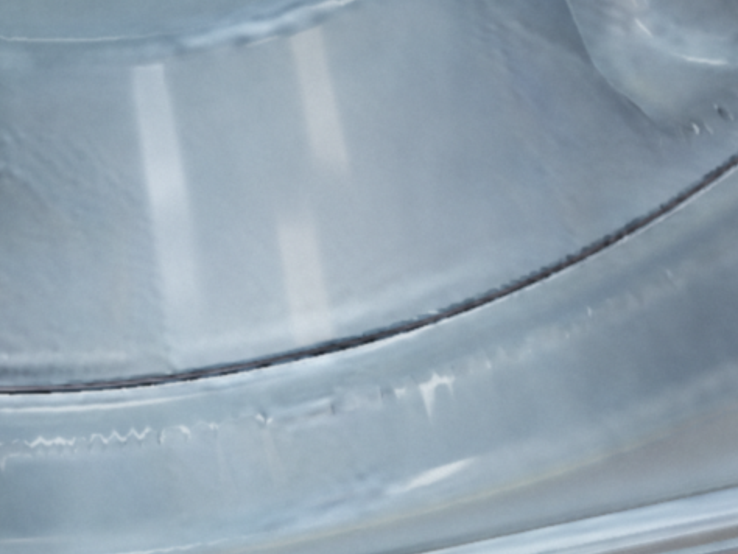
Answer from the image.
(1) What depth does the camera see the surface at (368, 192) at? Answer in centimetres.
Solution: about 30.8 cm
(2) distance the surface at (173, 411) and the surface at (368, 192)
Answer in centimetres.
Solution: about 6.7 cm
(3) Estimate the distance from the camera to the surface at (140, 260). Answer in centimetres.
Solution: about 30.4 cm
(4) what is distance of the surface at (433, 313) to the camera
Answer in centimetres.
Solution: about 29.4 cm
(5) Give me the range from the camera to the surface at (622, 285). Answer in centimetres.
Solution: about 28.2 cm
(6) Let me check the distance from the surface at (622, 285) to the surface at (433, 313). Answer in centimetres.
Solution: about 4.1 cm
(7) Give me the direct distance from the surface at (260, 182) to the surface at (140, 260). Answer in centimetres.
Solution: about 3.4 cm
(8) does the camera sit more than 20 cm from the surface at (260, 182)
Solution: yep
